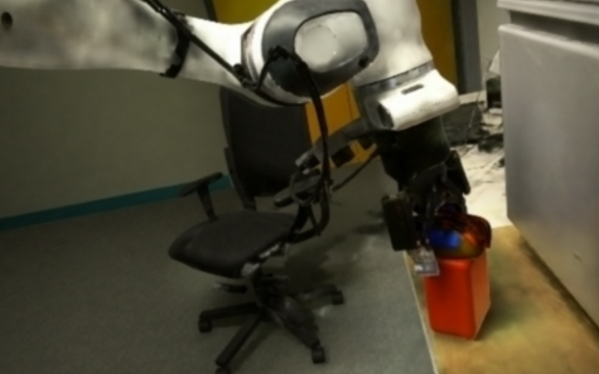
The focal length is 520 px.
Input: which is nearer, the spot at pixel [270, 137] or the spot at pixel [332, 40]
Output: the spot at pixel [332, 40]
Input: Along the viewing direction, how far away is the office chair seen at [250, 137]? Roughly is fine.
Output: 2.1 m
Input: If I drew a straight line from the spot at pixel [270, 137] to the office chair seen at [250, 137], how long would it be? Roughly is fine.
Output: 0.1 m
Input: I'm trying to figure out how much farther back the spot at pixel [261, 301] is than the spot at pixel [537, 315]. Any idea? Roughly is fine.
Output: 1.5 m
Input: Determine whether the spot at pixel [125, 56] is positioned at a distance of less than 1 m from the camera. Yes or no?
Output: yes
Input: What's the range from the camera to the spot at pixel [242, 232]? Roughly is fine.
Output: 2.0 m
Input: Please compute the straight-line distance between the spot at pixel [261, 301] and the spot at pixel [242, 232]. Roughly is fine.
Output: 0.3 m
